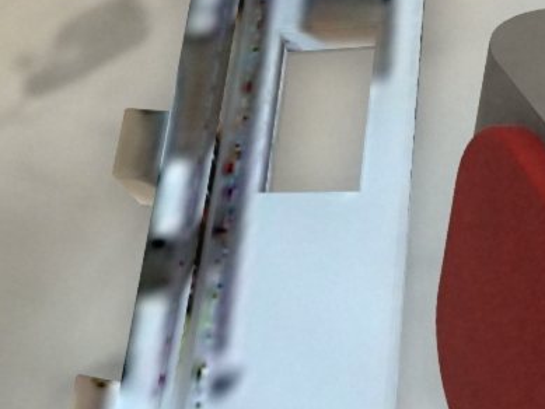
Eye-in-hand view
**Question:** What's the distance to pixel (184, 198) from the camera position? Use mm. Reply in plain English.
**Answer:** The z-distance from the camera to pixel (184, 198) is 129 mm.

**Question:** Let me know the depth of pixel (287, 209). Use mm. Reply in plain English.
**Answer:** Measured from the camera, pixel (287, 209) is 132 mm away.

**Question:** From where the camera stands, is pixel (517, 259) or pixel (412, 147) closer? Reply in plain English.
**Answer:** Of the two, pixel (517, 259) and pixel (412, 147), the one nearest the camera is pixel (517, 259).

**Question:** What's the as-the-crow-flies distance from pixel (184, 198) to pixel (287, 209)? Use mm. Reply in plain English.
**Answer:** The direct distance between pixel (184, 198) and pixel (287, 209) works out to 15 mm.

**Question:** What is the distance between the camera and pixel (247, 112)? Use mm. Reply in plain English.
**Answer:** The z-distance from the camera to pixel (247, 112) is 139 mm.

